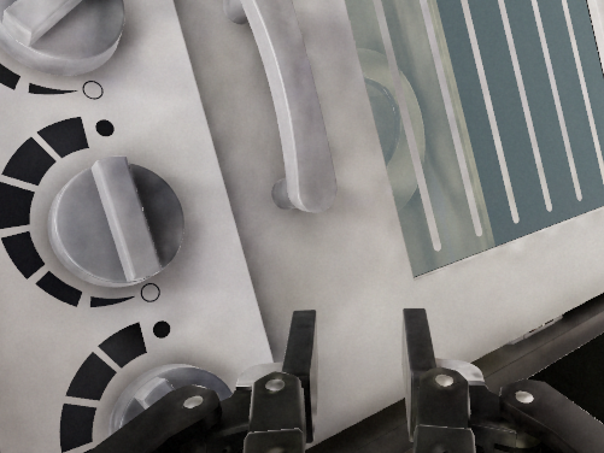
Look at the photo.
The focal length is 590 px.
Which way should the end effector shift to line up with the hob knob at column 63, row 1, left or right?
left
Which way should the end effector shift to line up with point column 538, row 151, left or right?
right
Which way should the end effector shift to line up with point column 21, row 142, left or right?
left
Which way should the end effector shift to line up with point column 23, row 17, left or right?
left
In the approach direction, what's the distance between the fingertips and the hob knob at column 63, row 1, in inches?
1.0 inches ahead.
